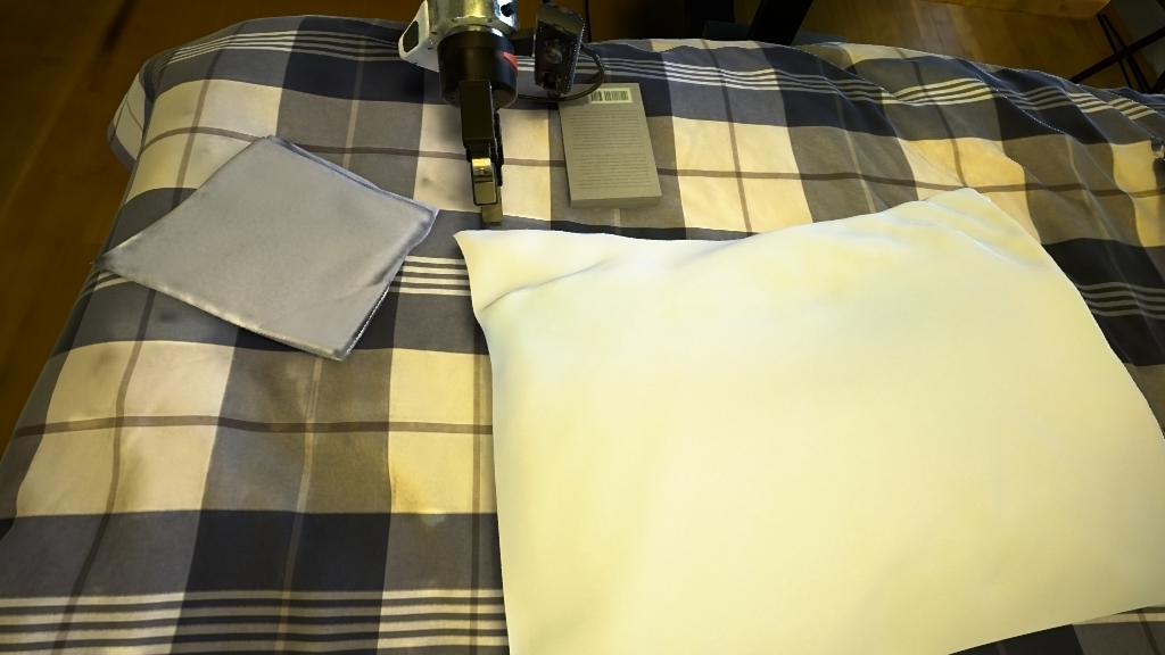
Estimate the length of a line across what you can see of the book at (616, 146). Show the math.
Actual size ≈ 10.6 cm
Edge pixels: (563, 153), (650, 142)
Size in the image = √((650 - 563)² + (153 - 142)²) = 88 px
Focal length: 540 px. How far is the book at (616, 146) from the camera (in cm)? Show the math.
Depth = focal length · actual size / size in the image = 540 · 10.6 / 88 = 65.0 cm
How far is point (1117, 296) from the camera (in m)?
0.632
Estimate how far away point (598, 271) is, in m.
0.492
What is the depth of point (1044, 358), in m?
0.505
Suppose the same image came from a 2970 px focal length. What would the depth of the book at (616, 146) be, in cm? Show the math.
Depth = focal length · actual size / size in the image = 2970 · 10.6 / 88 = 357.8 cm
